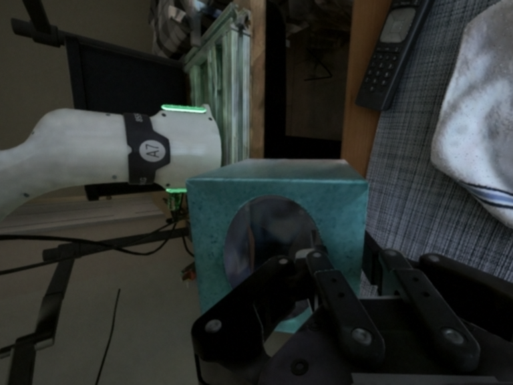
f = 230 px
The side-to-side move that centers the gripper on the black remote at (382, 68) is 7.8 cm to the right.
Projected onto the approach axis, the distance from the fingertips to the black remote at (382, 68) comes to 16.0 cm.
